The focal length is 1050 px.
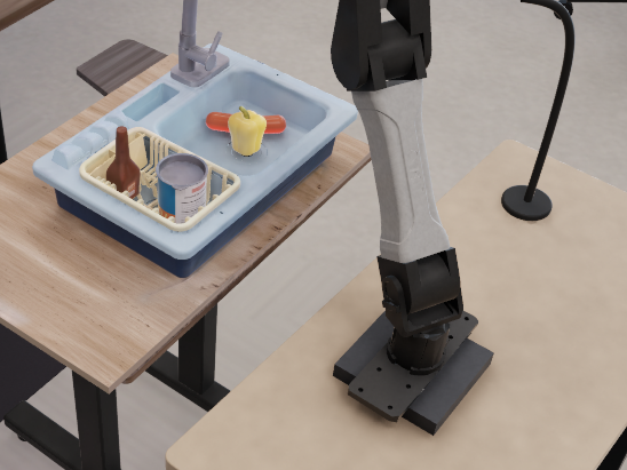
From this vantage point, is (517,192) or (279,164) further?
(517,192)

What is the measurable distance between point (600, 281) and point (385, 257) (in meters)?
0.39

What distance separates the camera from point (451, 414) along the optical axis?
4.107 feet

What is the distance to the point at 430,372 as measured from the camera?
1250 mm

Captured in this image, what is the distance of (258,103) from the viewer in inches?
61.56

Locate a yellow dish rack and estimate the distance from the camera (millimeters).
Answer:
(95, 165), 1360 millimeters

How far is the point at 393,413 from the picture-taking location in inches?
47.34

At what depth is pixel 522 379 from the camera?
1304 millimetres

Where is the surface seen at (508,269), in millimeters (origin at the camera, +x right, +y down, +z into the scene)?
(262, 47, 1446)

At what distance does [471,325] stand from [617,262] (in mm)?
281

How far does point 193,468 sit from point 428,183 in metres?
0.41

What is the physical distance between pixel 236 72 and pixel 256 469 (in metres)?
0.64

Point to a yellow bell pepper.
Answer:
(240, 130)

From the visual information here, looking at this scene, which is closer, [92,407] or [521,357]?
[521,357]

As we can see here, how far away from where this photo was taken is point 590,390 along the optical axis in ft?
4.27

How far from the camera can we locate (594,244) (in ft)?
4.92

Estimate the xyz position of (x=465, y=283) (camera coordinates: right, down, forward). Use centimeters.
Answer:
(20.1, 6.4, 141.9)

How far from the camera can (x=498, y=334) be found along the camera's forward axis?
1355mm

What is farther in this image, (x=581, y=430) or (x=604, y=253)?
(x=604, y=253)
